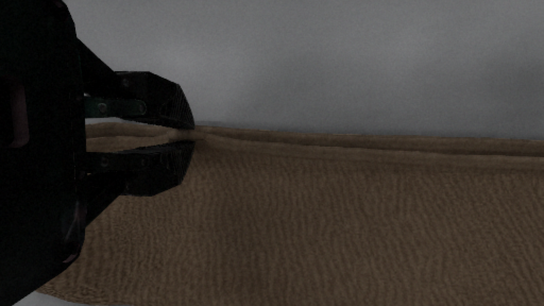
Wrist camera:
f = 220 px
| the surface at 446,45 from gripper fingertips | 29.9 cm |
| left/right shift for the surface at 540,158 | right 31.2 cm |
| finger alignment to the surface at 301,130 | right 10.5 cm; up 0.6 cm |
